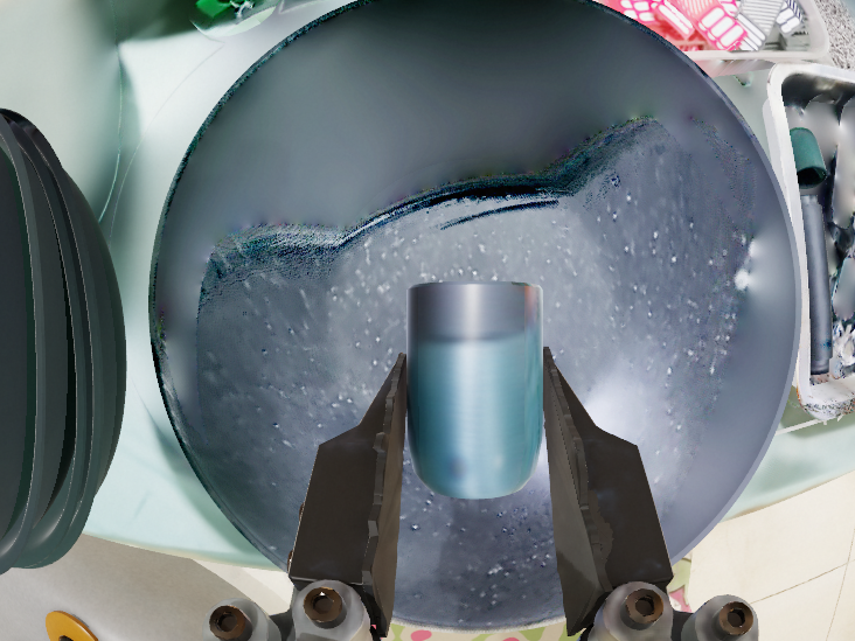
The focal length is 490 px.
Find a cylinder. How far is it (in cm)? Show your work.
Position in the image: (468, 338)
Opposite edges: (406, 389), (543, 389)
Size in the image = 543 - 406 = 137 px
Actual size ≈ 2.8 cm
Distance = focal length × actual size / size in the image = 490 × 2.8 / 137 = 10.0 cm
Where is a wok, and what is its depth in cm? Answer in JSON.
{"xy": [95, 260], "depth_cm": 22.6}
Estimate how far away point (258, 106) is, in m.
0.227
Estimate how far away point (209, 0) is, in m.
0.273
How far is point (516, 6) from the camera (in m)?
0.225
